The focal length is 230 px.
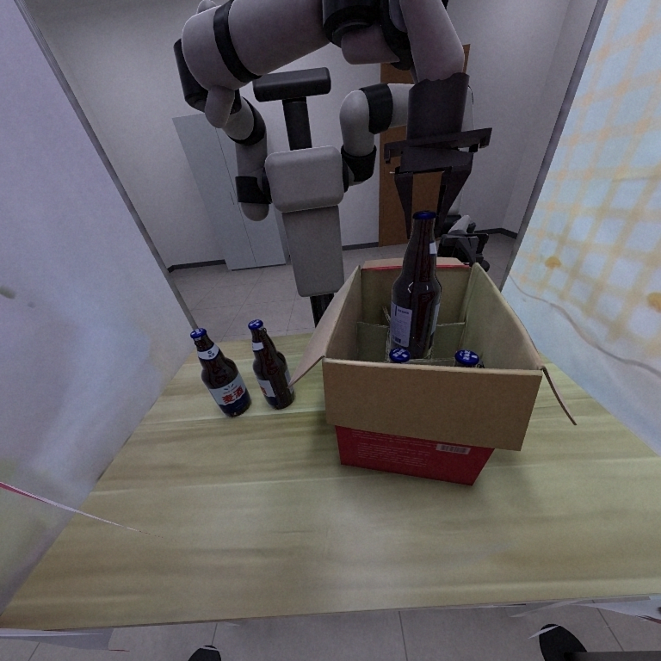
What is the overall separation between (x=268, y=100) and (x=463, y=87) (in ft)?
1.701

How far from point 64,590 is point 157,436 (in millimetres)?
229

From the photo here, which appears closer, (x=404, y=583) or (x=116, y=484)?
(x=404, y=583)

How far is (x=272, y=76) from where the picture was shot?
0.521 metres

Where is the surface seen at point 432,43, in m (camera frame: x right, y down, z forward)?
(0.089, -0.249, 0.202)

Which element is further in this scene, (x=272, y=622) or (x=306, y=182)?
(x=272, y=622)

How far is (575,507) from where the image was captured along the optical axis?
342 mm

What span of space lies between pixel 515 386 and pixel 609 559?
31.1 cm

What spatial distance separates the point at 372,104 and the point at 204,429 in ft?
2.668

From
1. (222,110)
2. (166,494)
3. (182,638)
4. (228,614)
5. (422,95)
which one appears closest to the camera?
(422,95)

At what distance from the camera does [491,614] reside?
0.723m

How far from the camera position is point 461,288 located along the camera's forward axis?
46.5 cm

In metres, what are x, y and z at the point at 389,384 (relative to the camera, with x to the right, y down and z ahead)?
(0.064, 0.058, 0.251)

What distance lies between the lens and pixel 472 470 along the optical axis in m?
0.348

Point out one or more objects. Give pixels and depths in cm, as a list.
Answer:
- brown beer bottle [425,289]: 31.8 cm
- cardboard bottle crate [451,412]: 24.6 cm

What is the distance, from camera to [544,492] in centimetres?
36.0

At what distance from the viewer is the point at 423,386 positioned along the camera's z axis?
24.3 cm

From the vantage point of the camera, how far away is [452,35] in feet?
0.658
